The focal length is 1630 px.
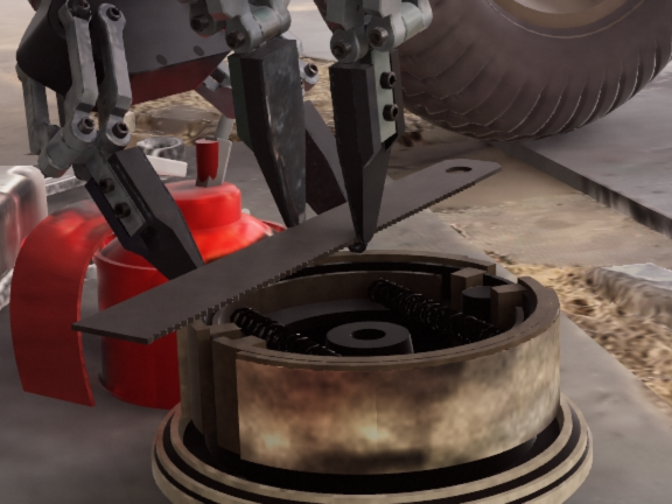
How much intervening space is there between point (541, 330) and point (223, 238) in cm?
17.4

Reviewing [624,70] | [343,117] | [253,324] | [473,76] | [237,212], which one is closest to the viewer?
[343,117]

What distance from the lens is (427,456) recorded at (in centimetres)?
49.3

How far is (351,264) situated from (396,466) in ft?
0.40

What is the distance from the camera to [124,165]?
20.96 inches

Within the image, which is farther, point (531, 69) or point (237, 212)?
point (531, 69)

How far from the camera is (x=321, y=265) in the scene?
23.45 inches

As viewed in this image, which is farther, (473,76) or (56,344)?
(473,76)

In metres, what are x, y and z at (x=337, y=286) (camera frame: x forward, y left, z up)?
(0.594, -0.001, -0.013)

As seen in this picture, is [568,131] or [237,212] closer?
[237,212]

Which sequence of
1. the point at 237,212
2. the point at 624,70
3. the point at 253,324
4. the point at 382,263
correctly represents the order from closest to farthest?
the point at 253,324
the point at 382,263
the point at 237,212
the point at 624,70

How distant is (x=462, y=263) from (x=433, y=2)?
409 mm

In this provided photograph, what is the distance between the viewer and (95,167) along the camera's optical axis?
0.54m

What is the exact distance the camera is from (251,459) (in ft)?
1.66

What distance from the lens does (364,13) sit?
0.47m

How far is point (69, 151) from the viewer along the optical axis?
530 mm

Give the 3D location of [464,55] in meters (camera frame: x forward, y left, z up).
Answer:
(0.999, -0.079, 0.121)

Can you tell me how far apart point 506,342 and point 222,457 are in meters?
0.10

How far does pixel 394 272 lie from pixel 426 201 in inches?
2.22

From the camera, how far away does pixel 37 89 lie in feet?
1.84

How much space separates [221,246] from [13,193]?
23.1 centimetres

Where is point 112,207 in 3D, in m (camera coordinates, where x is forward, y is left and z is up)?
(0.540, 0.074, 0.015)

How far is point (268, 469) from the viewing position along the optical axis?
511mm
